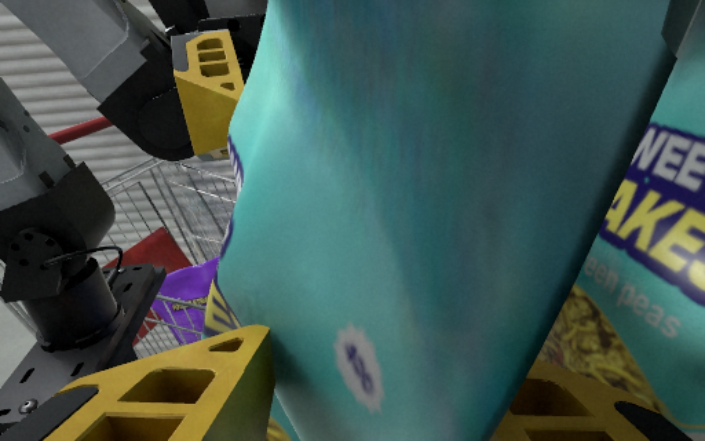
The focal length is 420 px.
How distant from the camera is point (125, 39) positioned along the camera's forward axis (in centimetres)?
26.4

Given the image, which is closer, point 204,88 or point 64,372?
point 204,88

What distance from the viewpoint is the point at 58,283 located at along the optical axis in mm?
324

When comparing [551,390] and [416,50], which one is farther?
[551,390]

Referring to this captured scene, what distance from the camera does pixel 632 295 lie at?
0.591 ft

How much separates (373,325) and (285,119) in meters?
0.05

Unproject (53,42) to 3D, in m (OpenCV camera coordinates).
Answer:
(-0.188, -0.112, 0.263)

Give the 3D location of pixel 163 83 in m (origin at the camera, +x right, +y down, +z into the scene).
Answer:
(-0.126, -0.091, 0.279)

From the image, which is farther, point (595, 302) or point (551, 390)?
point (595, 302)

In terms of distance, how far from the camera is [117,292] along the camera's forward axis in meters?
0.43

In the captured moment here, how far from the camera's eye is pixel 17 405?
317 millimetres

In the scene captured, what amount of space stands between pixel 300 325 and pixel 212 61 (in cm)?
13.4

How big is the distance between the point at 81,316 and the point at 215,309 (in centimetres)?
31.0

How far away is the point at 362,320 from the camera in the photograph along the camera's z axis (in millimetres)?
64

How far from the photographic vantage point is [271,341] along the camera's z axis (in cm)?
8.8

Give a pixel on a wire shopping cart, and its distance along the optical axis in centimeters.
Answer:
[163,245], 95.9 centimeters

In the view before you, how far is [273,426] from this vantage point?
15.4 cm

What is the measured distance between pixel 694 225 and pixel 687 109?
4.8cm
